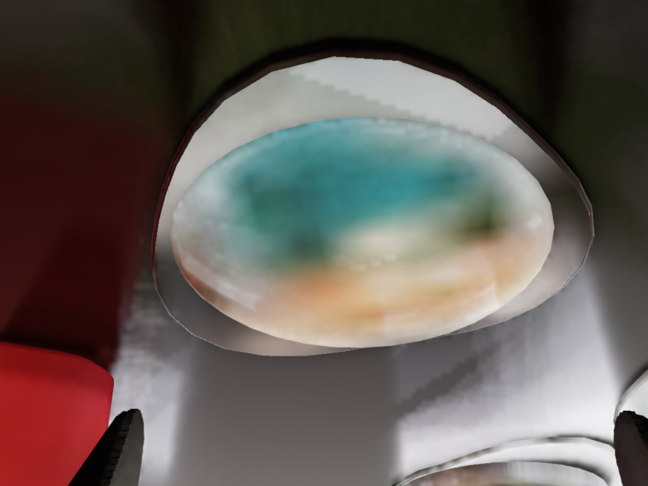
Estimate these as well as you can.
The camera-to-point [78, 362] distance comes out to 133 millimetres.
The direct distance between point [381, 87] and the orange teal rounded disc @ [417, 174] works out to 13 millimetres.
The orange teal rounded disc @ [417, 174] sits 92 millimetres from the camera.
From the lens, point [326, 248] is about 102 millimetres away.
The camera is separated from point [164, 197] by 99 millimetres.
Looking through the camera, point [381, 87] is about 83 millimetres away.
